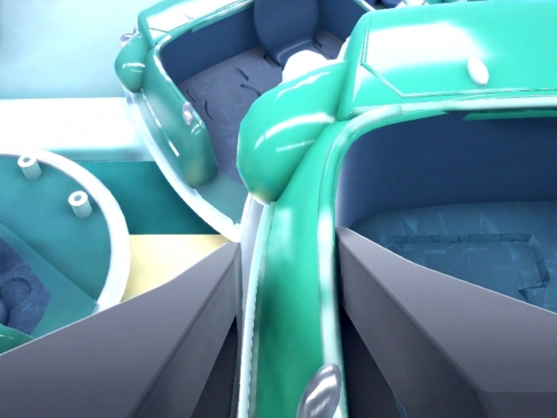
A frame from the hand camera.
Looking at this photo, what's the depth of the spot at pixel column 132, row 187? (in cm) ~34.8cm.
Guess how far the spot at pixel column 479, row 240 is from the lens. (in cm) ~13.6cm.
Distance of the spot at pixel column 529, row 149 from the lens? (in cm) ~12.6cm.
